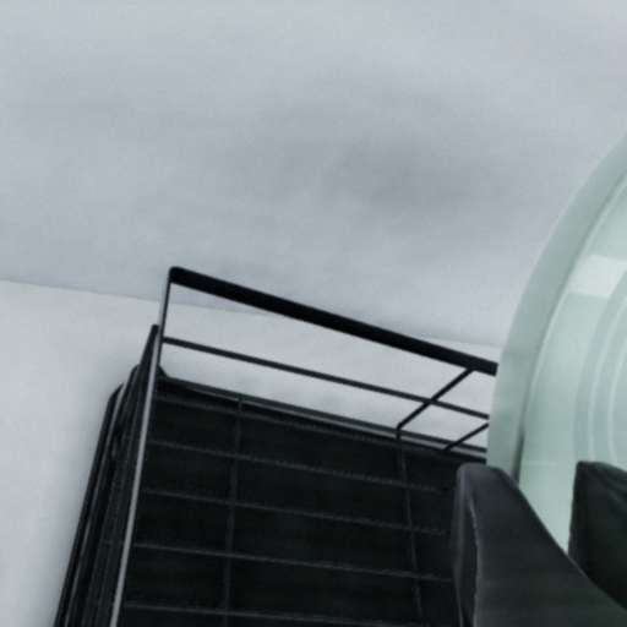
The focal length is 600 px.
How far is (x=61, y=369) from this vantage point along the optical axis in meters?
0.373

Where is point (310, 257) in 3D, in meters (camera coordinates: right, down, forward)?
(-0.002, -0.039, 0.420)

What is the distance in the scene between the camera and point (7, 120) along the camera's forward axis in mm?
294

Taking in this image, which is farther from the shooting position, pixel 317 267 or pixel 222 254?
pixel 317 267

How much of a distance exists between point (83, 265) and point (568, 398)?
32.6 cm

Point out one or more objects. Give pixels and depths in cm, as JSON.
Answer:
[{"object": "black dish rack", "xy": [225, 290], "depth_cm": 30.7}]

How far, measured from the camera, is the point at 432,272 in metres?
0.459

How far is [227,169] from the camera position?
0.342 m

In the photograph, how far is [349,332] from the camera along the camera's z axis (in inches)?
13.19

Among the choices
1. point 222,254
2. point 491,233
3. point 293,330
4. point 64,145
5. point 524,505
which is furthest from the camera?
point 293,330

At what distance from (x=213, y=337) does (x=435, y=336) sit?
0.212m

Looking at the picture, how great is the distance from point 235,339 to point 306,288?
2.58 inches

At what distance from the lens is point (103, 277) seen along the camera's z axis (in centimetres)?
40.3

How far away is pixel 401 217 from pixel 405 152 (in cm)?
5.7

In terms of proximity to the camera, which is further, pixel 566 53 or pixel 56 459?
pixel 56 459

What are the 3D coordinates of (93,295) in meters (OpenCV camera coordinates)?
(-0.151, -0.012, 0.413)

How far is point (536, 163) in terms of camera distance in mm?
377

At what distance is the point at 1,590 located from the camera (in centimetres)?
29.6
